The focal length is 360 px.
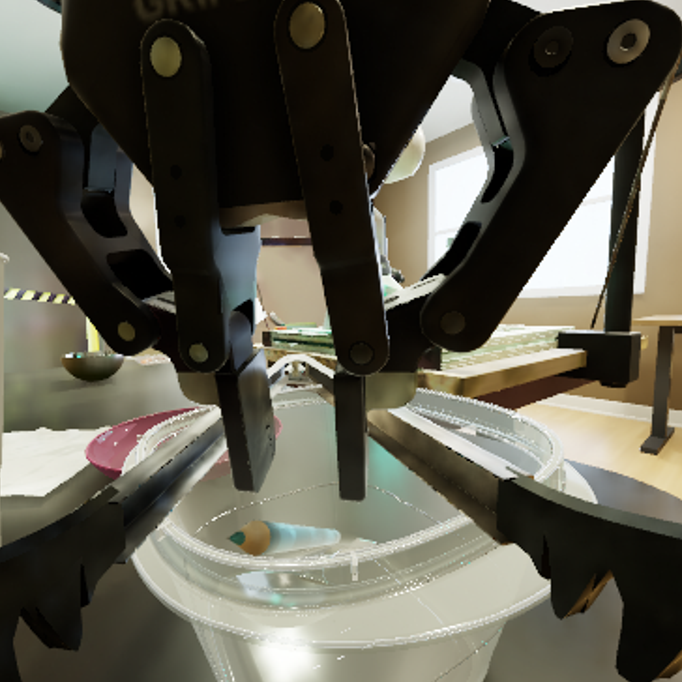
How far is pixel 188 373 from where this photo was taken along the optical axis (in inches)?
3.53

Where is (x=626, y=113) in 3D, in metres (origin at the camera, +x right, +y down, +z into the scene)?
(0.043, -0.035, 0.063)

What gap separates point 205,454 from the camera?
4.68 inches

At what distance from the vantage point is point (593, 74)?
2.43 inches

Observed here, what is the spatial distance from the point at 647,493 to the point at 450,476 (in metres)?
0.274

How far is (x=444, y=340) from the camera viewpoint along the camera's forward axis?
0.077 metres

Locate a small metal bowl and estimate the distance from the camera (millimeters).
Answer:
[85, 364], 663 millimeters

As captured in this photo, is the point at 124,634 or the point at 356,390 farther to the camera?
the point at 124,634

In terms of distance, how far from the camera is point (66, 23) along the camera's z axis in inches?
2.55

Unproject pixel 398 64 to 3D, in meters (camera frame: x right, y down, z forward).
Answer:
(0.008, -0.047, 0.064)

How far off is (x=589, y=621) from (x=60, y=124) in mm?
261

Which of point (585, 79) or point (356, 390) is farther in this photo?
point (356, 390)

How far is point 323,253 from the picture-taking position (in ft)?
0.226

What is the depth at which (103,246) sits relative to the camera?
0.270 ft

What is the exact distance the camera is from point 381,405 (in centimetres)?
8.8

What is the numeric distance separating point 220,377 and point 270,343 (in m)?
0.778

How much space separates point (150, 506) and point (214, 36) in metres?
0.104

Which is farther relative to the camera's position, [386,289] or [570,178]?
[386,289]
